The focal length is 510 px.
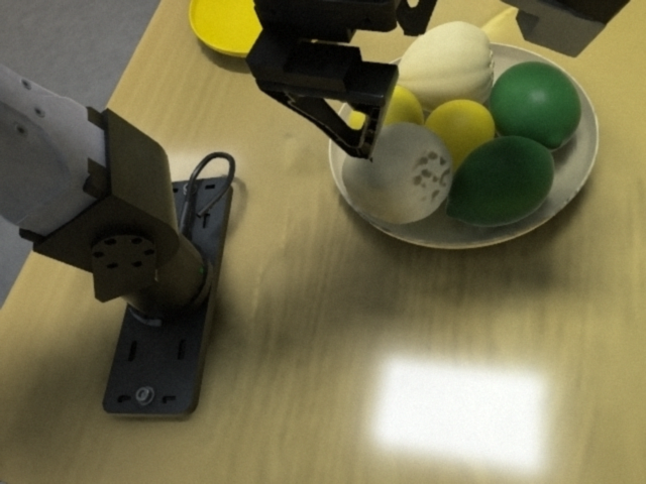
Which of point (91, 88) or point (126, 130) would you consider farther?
point (91, 88)

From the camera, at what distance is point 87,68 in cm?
189.7

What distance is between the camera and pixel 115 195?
26.2cm

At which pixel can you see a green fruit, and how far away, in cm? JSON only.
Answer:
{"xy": [507, 192], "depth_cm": 32.4}

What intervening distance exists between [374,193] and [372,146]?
0.068m

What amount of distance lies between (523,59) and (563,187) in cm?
12.0

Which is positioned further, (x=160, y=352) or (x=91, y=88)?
(x=91, y=88)

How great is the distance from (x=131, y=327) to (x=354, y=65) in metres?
0.273

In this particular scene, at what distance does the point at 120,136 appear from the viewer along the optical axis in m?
0.292

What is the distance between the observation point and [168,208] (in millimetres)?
299

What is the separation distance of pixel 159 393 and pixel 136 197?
0.155 meters

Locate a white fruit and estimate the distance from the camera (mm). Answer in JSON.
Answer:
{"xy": [401, 184], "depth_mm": 324}

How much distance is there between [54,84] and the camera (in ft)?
6.222

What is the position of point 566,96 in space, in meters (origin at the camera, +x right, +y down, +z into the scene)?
(0.163, -0.097, 0.344)

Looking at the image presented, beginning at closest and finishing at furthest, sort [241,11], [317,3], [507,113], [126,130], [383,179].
1. [317,3]
2. [126,130]
3. [383,179]
4. [507,113]
5. [241,11]

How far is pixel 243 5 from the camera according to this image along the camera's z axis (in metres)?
0.576

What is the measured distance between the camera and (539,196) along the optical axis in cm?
32.9

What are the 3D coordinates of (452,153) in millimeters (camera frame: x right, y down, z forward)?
(92, -63, 365)

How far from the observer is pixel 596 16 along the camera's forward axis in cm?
19.8
